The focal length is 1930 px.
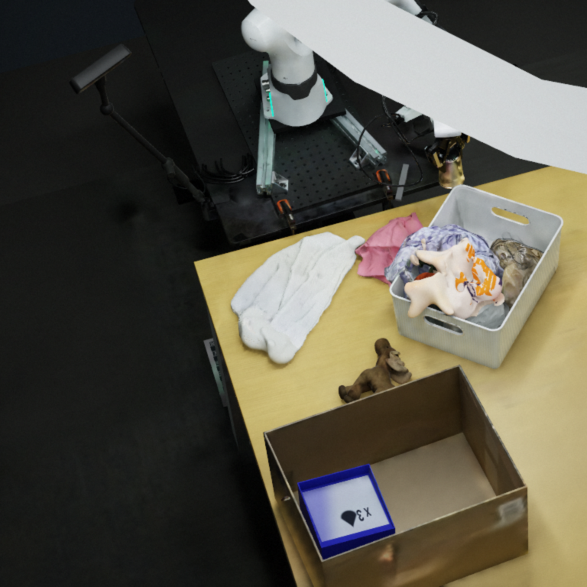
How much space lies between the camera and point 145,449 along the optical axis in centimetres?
541.0

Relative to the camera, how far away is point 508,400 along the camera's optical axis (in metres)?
4.50

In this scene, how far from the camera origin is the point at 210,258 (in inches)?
191.29

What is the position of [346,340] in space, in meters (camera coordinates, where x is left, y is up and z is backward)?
(-0.128, -0.113, -4.654)

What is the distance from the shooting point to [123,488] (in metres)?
5.33

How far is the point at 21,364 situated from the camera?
564.3cm

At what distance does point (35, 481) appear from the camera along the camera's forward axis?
537.5 cm

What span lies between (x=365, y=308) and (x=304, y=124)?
0.59m

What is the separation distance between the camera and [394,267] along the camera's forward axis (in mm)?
4576

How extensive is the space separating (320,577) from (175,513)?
1.26 m

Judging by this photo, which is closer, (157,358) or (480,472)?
(480,472)

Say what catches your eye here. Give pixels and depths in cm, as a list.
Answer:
- brown moose (367, 378): 451.5 cm
- white towel (279, 312): 469.1 cm
- light peach cloth (454, 274): 450.5 cm
- white storage box (477, 205): 473.6 cm

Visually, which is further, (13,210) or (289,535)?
(13,210)

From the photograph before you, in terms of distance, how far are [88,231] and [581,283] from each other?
72.29 inches

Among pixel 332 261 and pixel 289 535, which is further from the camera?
pixel 332 261

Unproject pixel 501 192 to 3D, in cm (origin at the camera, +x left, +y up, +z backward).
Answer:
(-52.7, 25.5, -490.6)

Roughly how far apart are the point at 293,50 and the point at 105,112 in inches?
20.62

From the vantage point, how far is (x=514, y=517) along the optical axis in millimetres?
4098
